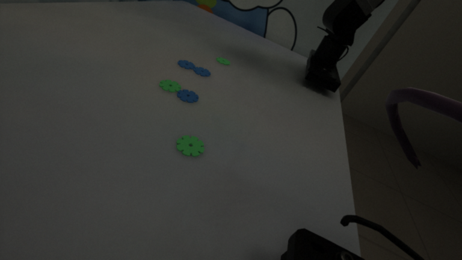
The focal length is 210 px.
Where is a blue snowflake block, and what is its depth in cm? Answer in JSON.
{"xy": [183, 98], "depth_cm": 31.2}
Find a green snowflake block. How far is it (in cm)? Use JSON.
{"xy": [195, 153], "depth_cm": 24.0}
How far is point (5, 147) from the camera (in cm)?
17.8
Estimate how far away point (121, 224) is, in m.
0.163
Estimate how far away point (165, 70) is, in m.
0.362
